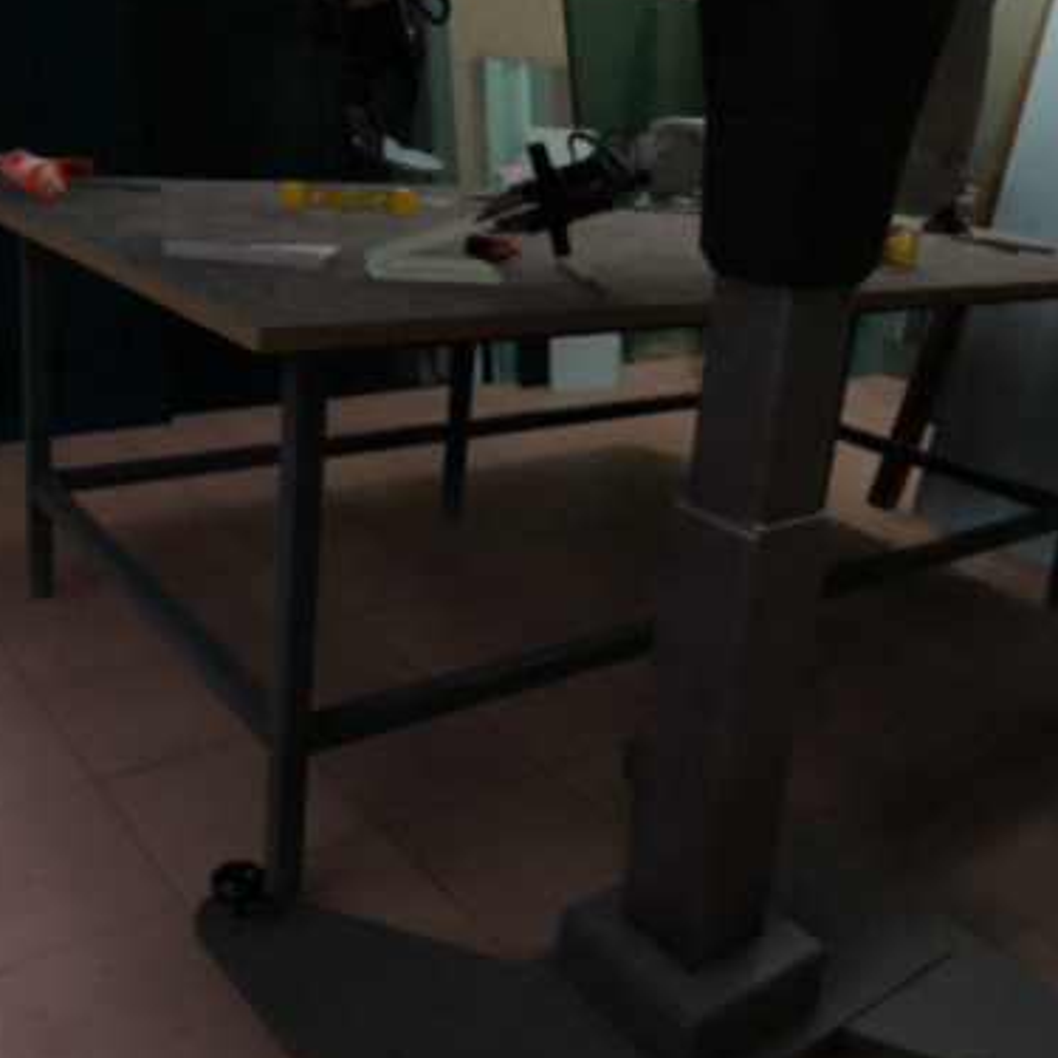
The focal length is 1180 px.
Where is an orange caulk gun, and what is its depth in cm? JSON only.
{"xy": [43, 179], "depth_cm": 186.2}
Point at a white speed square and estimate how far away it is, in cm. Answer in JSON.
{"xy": [224, 252], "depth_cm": 145.8}
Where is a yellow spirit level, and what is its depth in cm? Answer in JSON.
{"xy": [331, 198], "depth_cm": 207.3}
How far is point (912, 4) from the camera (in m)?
0.991
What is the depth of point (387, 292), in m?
1.356
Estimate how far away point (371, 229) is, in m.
1.859
